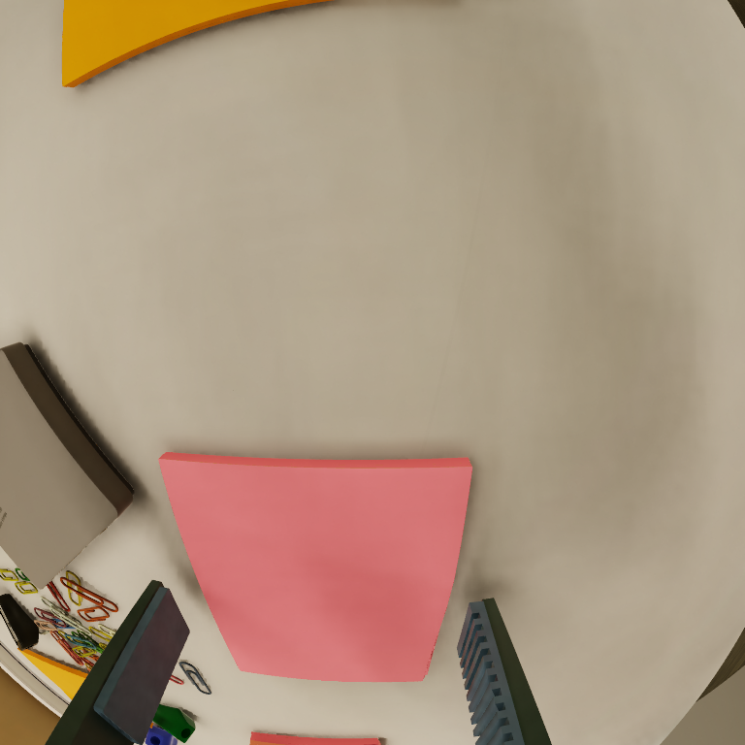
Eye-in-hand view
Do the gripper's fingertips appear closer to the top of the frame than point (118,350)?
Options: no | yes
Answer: no
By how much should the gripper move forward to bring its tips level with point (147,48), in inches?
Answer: 0.3 inches
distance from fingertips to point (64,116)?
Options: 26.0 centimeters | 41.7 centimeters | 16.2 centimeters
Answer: 16.2 centimeters
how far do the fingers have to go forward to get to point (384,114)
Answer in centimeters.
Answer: 1.1 centimeters
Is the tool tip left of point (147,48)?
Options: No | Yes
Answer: No
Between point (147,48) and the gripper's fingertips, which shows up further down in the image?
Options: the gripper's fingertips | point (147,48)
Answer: the gripper's fingertips
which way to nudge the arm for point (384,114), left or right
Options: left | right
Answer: right
